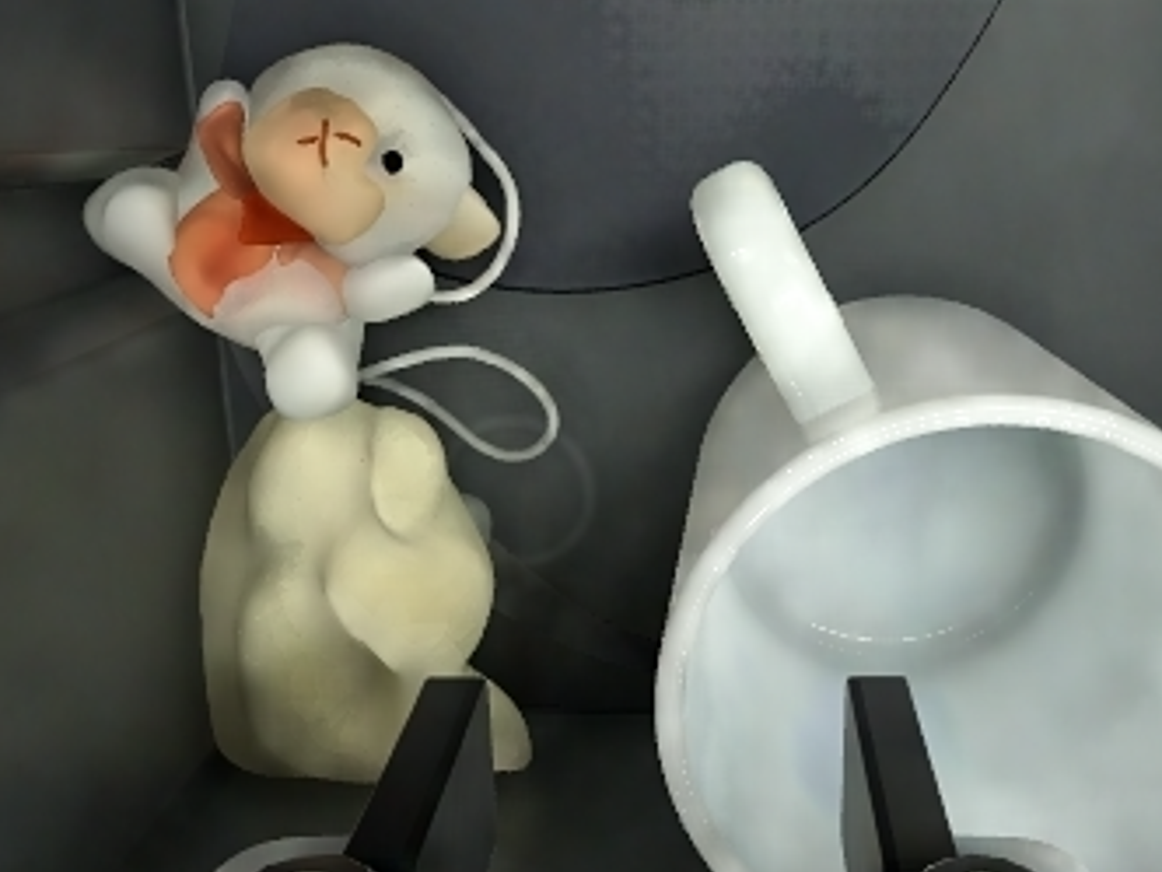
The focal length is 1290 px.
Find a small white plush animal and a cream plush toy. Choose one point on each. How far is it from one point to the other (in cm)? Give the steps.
Small white plush animal: pixel (236, 222), depth ≈ 20.5 cm
Cream plush toy: pixel (323, 607), depth ≈ 21.4 cm
Offset in the image plane ≈ 6.3 cm
Depth offset = 21.4 − 20.5 = 0.9 cm
Distance = √(offset in the image plane² + depth offset²) = √(6.3² + 0.9²) = 6.4 cm
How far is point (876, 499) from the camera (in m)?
0.23
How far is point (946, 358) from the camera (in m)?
0.17
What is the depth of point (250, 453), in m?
0.23
